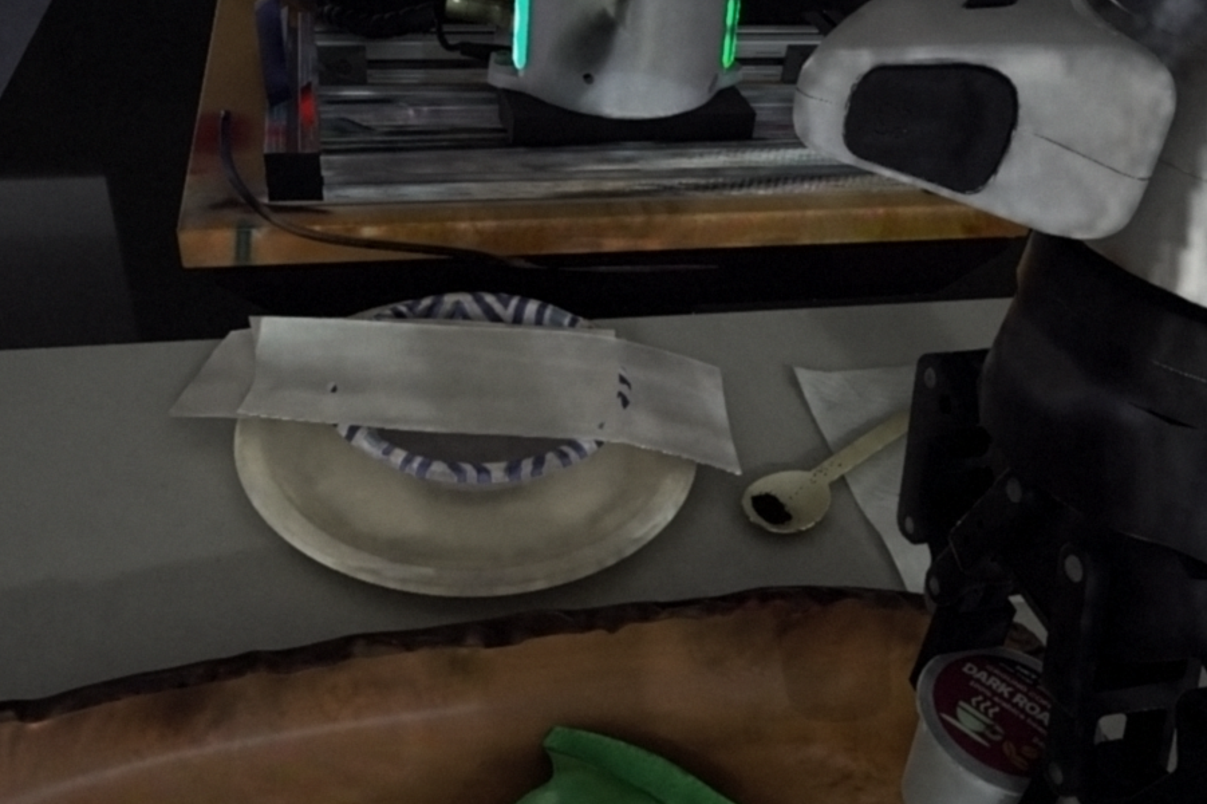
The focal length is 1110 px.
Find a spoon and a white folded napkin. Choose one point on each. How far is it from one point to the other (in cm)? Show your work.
Spoon: at (789, 497), depth ≈ 53.4 cm
White folded napkin: at (482, 365), depth ≈ 54.0 cm
Difference across the image ≈ 16.1 cm
Depth difference = 54.0 − 53.4 = 0.6 cm
Straight-line distance = √(difference across the image² + depth difference²) = √(16.1² + 0.6²) = 16.1 cm
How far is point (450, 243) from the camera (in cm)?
74.7
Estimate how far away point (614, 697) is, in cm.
40.2
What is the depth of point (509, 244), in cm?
75.5
